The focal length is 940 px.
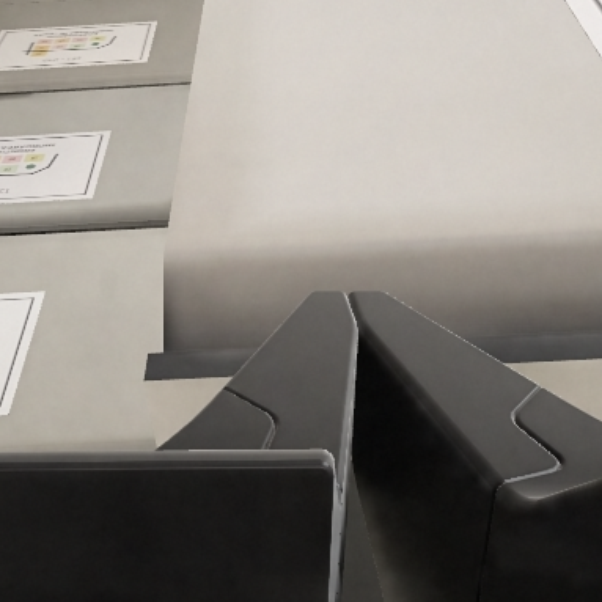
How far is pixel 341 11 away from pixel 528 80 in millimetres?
69

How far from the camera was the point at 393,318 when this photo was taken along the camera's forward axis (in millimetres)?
97

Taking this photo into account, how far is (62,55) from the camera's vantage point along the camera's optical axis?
121.3 centimetres

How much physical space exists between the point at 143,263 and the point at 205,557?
793mm

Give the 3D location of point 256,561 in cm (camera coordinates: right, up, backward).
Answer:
(-0.2, -1.1, -3.8)

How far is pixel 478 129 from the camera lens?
0.702ft

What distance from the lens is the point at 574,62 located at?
241mm

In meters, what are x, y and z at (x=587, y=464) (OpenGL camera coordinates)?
(0.019, -0.011, -0.063)

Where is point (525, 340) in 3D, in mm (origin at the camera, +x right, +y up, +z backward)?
(36, -6, -153)

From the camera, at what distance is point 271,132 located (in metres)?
0.218

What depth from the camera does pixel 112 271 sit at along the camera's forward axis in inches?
31.92

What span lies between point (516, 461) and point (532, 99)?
17.6 centimetres

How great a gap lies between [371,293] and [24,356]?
654 millimetres

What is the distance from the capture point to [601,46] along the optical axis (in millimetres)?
248

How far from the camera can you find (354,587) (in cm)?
63.3

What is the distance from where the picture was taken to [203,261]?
0.582ft

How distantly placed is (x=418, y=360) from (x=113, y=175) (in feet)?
2.951

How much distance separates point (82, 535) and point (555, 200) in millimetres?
165
